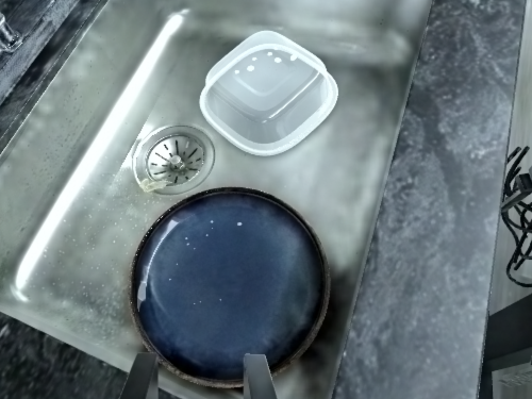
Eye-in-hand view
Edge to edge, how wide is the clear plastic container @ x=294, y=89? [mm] 161 mm.
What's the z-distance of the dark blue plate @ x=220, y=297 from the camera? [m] 0.463 m.
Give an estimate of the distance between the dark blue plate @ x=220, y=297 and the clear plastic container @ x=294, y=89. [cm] 27.4 cm.
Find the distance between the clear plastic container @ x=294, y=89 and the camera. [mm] 533 mm.
